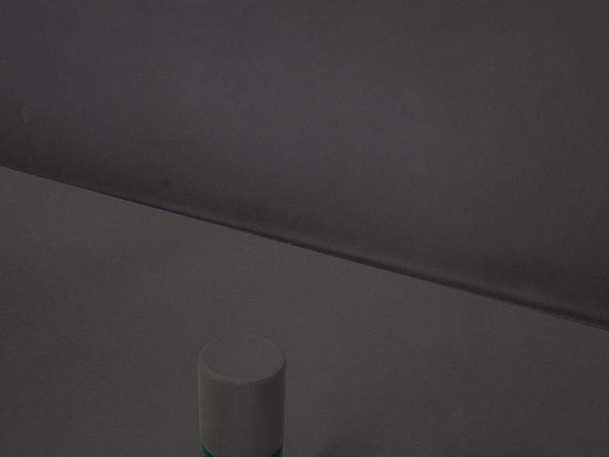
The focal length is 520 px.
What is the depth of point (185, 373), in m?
0.246
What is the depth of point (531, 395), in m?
0.231
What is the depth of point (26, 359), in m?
0.256
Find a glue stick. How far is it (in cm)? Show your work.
Location: (238, 428)
Edge pixels: (198, 397), (285, 397)
Size in pixels = 285 - 198 = 87 px
Real size ≈ 1.9 cm
Depth = focal length × real size / size in pixels = 520 × 1.9 / 87 = 11.4 cm
